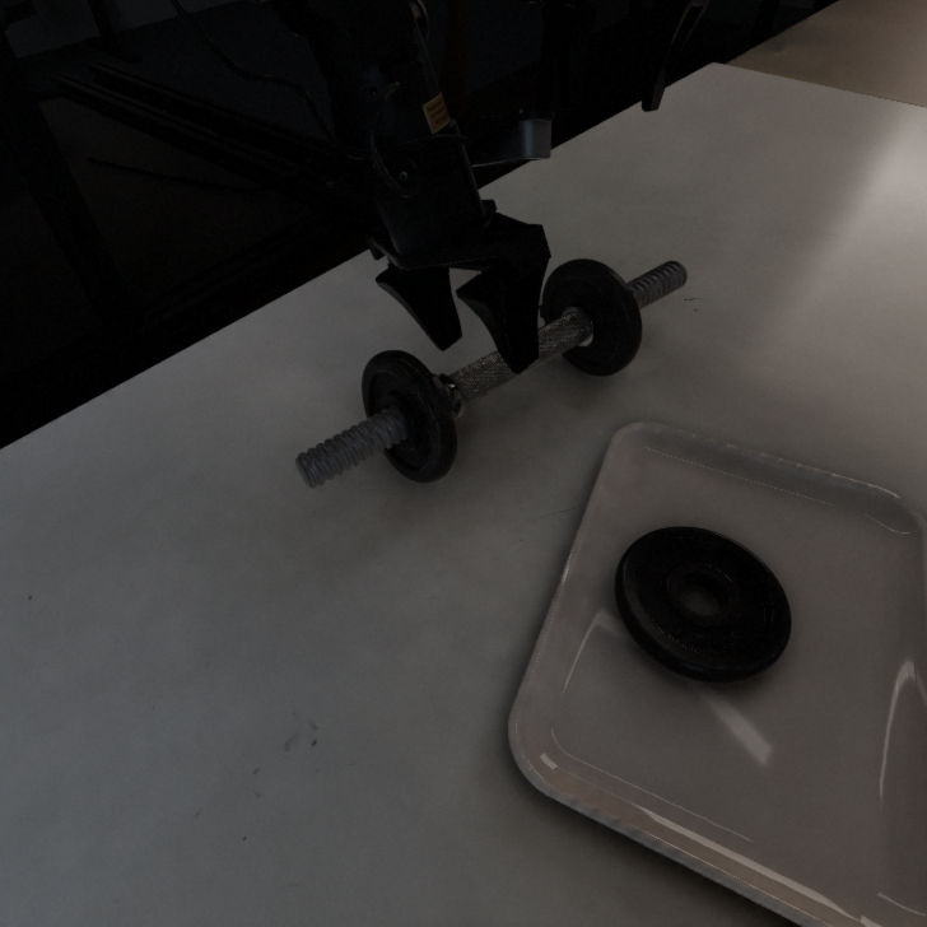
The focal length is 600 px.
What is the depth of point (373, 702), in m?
0.33
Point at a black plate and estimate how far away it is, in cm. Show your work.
Pixel: (432, 442)
Edge pixels: (383, 351), (441, 479)
Apparent size = √((441 − 383)² + (479 − 351)²) = 141 px
Actual size ≈ 9.0 cm
Depth = focal length × actual size ÷ apparent size = 600 × 9.0 ÷ 141 = 38.3 cm
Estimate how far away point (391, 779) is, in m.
0.30
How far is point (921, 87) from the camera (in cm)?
85.9
